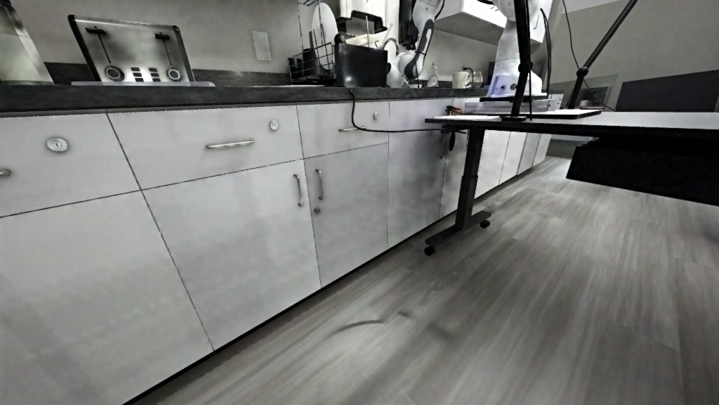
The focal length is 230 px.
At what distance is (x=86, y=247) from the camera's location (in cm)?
47.5

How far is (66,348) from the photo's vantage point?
0.50 m

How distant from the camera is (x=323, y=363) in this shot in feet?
2.56

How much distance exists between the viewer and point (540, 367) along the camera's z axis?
2.437ft

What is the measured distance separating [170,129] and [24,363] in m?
0.56

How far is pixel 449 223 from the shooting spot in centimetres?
162.1

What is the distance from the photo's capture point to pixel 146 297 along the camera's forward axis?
569mm

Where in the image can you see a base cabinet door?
(240, 216)

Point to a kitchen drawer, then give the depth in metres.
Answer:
(80,153), 0.434 metres

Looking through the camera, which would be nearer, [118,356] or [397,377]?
[118,356]

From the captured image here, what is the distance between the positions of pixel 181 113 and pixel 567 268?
1.68 m

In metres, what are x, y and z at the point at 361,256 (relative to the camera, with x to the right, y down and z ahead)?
(0.008, 0.256, 1.067)

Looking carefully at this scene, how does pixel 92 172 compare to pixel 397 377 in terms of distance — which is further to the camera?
pixel 397 377

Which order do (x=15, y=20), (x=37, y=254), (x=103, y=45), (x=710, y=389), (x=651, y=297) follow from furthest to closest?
(x=651, y=297), (x=710, y=389), (x=103, y=45), (x=15, y=20), (x=37, y=254)

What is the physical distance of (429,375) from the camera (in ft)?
2.40

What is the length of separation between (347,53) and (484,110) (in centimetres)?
63.3

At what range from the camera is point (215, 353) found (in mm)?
818

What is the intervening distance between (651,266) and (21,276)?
88.25 inches

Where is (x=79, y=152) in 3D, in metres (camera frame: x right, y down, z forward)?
(-0.534, -0.094, 0.433)
